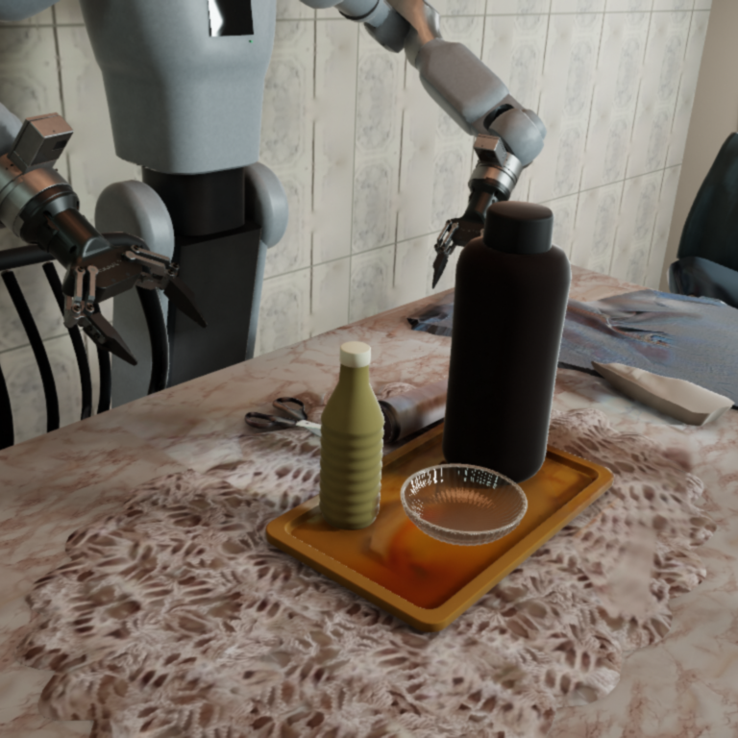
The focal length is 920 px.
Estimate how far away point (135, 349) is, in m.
1.426
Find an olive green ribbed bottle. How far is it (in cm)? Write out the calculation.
Location: (364, 442)
Opposite edges: (321, 445), (382, 448)
Size in pixels = √((382 − 321)² + (448 − 445)²) = 61 px
Actual size ≈ 5.7 cm
Depth = focal length × actual size ÷ size in pixels = 920 × 5.7 ÷ 61 = 86.0 cm
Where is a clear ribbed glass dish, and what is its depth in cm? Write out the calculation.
Location: (461, 521)
Opposite edges: (402, 504), (527, 504)
Size in pixels = 527 − 402 = 125 px
Actual size ≈ 12.2 cm
Depth = focal length × actual size ÷ size in pixels = 920 × 12.2 ÷ 125 = 89.8 cm
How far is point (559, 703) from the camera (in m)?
0.708
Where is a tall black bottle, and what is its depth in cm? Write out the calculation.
Location: (493, 301)
Opposite edges: (450, 351), (557, 366)
Size in pixels = √((557 − 450)² + (366 − 351)²) = 108 px
Actual size ≈ 10.9 cm
Depth = focal length × actual size ÷ size in pixels = 920 × 10.9 ÷ 108 = 92.9 cm
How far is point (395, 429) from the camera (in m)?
1.029
